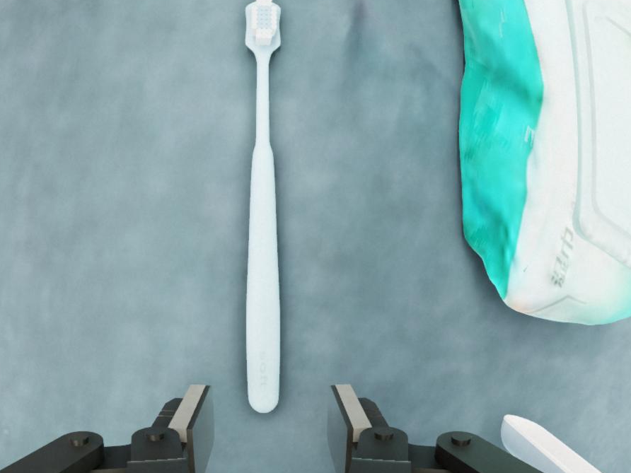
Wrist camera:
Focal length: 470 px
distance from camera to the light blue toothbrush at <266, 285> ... 19.5cm
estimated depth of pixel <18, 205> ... 19.0cm
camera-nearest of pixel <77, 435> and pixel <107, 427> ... Pixel <77, 435>
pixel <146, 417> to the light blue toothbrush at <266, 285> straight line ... 8.7cm
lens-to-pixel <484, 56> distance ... 18.7cm
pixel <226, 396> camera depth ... 20.3cm
